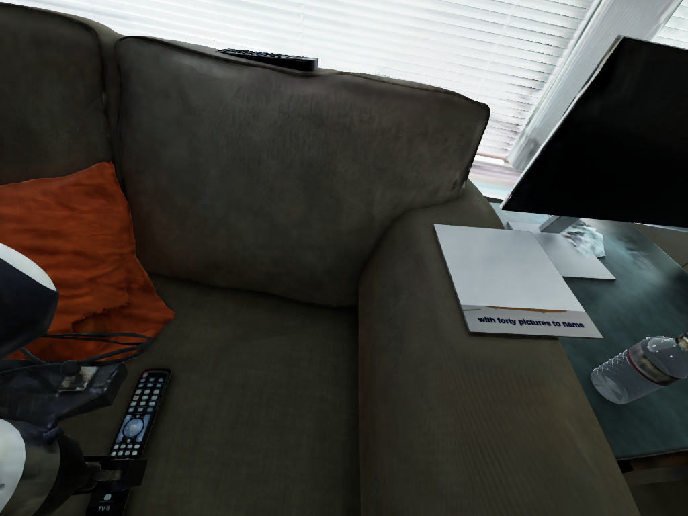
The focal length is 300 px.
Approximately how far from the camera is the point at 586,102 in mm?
483

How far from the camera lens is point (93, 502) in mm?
409

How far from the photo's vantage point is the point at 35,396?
0.939ft

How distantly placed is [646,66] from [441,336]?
19.89 inches

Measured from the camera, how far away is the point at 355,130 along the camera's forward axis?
1.786ft

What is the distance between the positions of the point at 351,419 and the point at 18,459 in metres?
0.463

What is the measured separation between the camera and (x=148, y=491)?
0.440 metres

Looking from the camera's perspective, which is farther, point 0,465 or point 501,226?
point 501,226

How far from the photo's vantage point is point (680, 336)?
425 mm

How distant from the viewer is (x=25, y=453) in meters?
0.235

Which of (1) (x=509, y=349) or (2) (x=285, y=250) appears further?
(2) (x=285, y=250)

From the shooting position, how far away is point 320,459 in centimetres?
51.2

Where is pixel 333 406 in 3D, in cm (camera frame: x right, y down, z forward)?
(-2.0, 28.6, 58.1)

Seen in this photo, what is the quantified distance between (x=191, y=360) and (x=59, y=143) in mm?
485

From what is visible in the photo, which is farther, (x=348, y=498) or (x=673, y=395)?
(x=673, y=395)

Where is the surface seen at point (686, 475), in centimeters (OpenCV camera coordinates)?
(68.2, 43.2, 60.0)

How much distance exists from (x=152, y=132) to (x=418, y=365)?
2.048 feet
